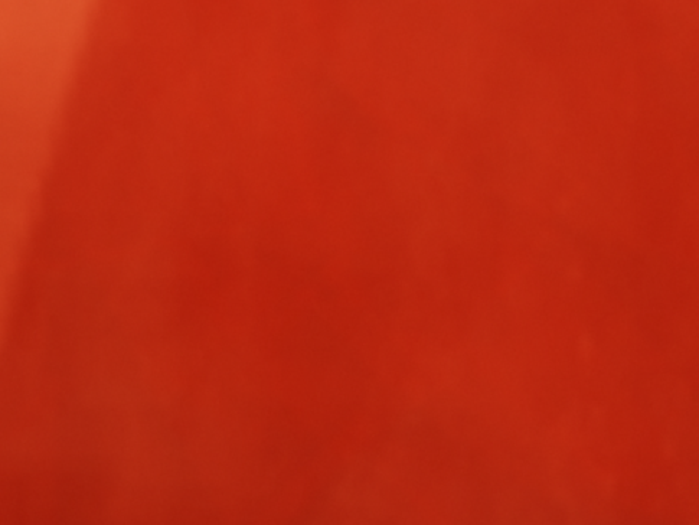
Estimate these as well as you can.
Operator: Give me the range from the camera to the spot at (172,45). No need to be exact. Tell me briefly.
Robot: The scene depth at the spot at (172,45) is 0.07 metres.
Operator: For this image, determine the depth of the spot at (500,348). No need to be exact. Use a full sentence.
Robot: From where the picture was taken, the spot at (500,348) is about 0.06 metres away.
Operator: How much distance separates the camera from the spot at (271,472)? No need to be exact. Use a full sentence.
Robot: From the viewpoint of this photo, the spot at (271,472) is 0.06 metres away.
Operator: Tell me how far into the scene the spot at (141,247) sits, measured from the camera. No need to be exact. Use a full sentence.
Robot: Seen from the camera, the spot at (141,247) lies at a depth of 0.07 metres.
